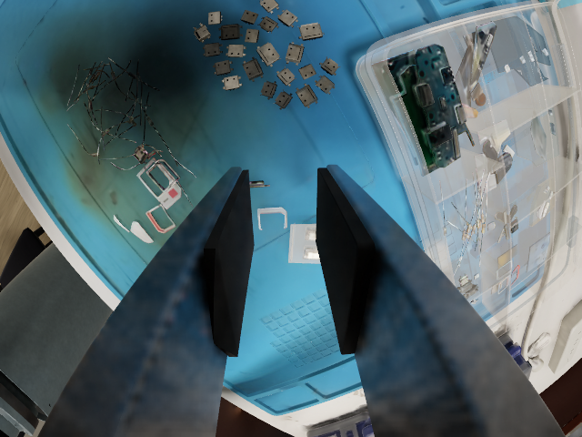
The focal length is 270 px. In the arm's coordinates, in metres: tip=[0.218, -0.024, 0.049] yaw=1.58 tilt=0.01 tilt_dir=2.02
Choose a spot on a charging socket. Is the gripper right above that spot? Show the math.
Charging socket: at (310, 35)
Spot straight below the gripper: (283, 175)
Gap right in the picture: about 0.013 m
Gap up in the picture: about 0.068 m
Picture right, in the arm's axes = (cos(yaw), sin(yaw)) = (cos(1.58), sin(1.58)) = (-0.009, 1.000)
Picture up, in the arm's axes = (-sin(yaw), cos(yaw)) = (-1.000, -0.009)
Move = gap right * picture right + gap up * picture up = 0.013 * (-0.009, 1.000) + 0.068 * (-1.000, -0.009) = (-0.068, 0.012) m
New position = tip + move = (0.218, -0.024) + (-0.068, 0.012) = (0.150, -0.012) m
Distance to move = sqrt((-0.068)^2 + 0.012^2) = 0.069 m
Lined up (within 0.02 m)? 0.069 >= 0.02, so no
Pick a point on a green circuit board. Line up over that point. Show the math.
Green circuit board: at (436, 84)
Spot straight below the gripper: (283, 175)
Gap right in the picture: about 0.058 m
Gap up in the picture: about 0.046 m
Picture right, in the arm's axes = (cos(yaw), sin(yaw)) = (cos(1.58), sin(1.58)) = (-0.009, 1.000)
Picture up, in the arm's axes = (-sin(yaw), cos(yaw)) = (-1.000, -0.009)
Move = gap right * picture right + gap up * picture up = 0.058 * (-0.009, 1.000) + 0.046 * (-1.000, -0.009) = (-0.047, 0.058) m
New position = tip + move = (0.218, -0.024) + (-0.047, 0.058) = (0.171, 0.034) m
Distance to move = sqrt((-0.047)^2 + 0.058^2) = 0.075 m
Lined up already (within 0.02 m)? 0.075 >= 0.02, so no
